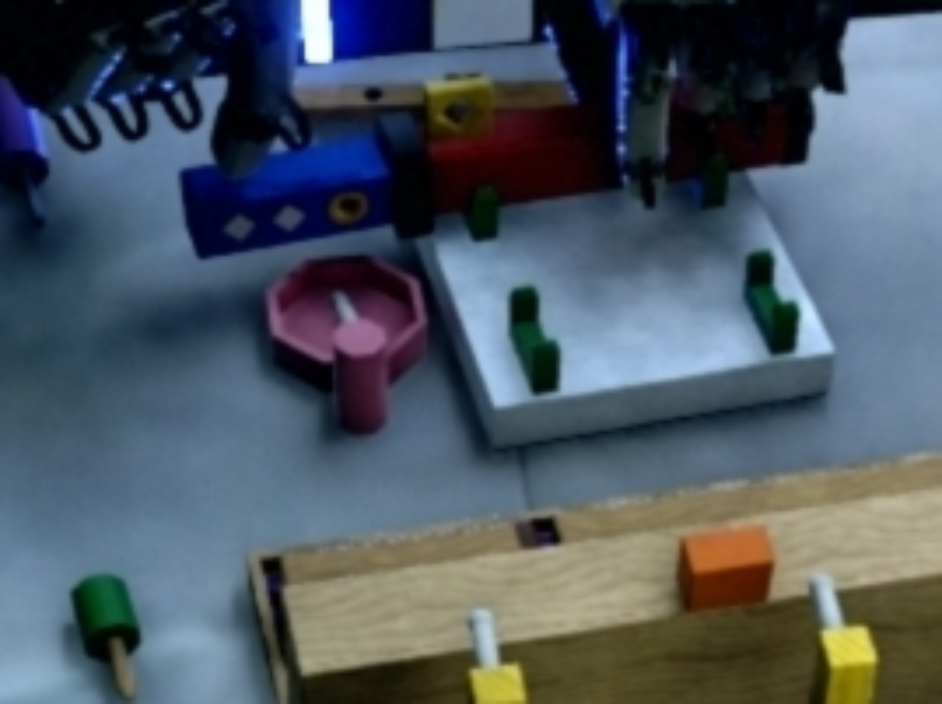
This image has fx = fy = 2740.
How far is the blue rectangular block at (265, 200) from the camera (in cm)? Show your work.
Physical size ≈ 7.4 cm
Edges: (186, 215), (391, 179)
Size in pixels = √((391 - 186)² + (215 - 179)²) = 208 px
Depth = focal length × physical size / size in pixels = 2740 × 7.4 / 208 = 97.5 cm
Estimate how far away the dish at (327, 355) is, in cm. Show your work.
Physical size ≈ 5.7 cm
Edges: (269, 344), (427, 344)
Size in pixels = 427 - 269 = 158 px
Depth = focal length × physical size / size in pixels = 2740 × 5.7 / 158 = 98.8 cm
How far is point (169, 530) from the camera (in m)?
0.947
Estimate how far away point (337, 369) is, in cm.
96.6
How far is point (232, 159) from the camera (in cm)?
95.5
